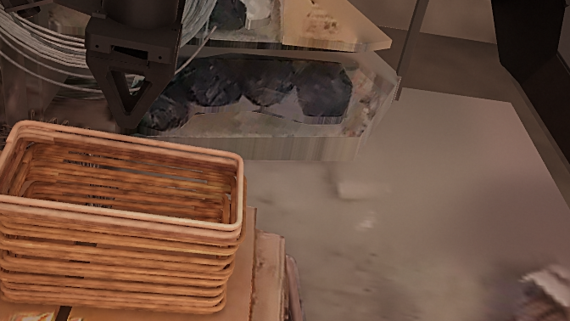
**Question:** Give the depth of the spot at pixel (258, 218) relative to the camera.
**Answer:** It's 2291 mm away.

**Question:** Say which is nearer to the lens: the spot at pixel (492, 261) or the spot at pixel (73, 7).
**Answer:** Going with the spot at pixel (73, 7).

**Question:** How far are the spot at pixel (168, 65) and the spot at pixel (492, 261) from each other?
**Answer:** Looks like 2019 mm.

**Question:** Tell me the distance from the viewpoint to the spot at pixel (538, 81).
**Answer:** I'd say 544 mm.

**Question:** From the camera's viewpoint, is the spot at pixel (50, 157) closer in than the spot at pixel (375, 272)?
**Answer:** Yes

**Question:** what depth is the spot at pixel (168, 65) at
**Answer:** It's about 509 mm away.

